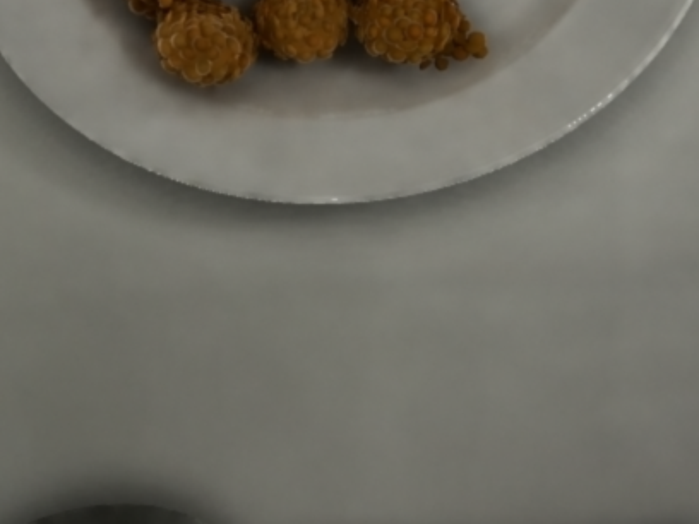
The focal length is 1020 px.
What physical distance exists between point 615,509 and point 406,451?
0.045 meters

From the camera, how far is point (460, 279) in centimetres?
23.4

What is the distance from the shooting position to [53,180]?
24.7cm

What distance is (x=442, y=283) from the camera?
23.3cm

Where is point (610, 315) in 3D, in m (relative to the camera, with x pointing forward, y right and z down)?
(0.229, 0.058, 0.012)

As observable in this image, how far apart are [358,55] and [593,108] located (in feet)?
0.194

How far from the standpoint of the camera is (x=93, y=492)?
0.220 metres

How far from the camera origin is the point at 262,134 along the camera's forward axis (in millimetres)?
233

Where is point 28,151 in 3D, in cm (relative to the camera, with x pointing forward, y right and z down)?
(25.0, -7.9, -2.7)

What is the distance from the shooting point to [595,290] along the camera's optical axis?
0.231 meters

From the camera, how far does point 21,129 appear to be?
0.827 ft

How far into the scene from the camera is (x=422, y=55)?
240 mm

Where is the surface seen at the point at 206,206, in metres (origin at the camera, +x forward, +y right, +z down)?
(0.243, -0.034, -0.013)

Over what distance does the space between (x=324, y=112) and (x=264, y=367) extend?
0.201 feet

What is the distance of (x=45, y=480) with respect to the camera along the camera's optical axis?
0.221 m

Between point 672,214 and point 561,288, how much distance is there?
0.104 ft

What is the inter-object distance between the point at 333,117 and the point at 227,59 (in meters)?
0.028
